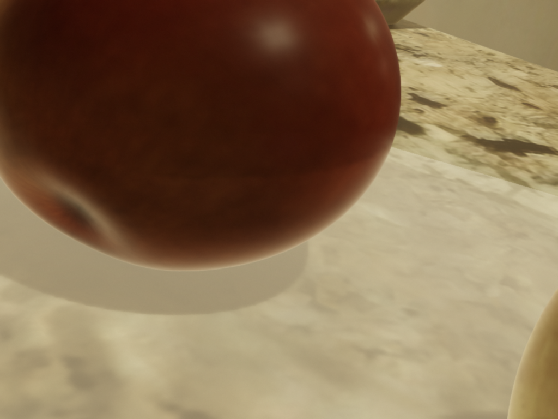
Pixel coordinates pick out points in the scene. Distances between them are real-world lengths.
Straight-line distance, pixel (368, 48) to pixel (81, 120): 4.0 centimetres.
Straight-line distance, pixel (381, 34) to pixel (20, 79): 5.1 centimetres.
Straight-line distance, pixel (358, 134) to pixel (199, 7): 2.7 centimetres.
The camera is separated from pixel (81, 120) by 9.0 centimetres.
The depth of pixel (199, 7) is 9.0 centimetres.
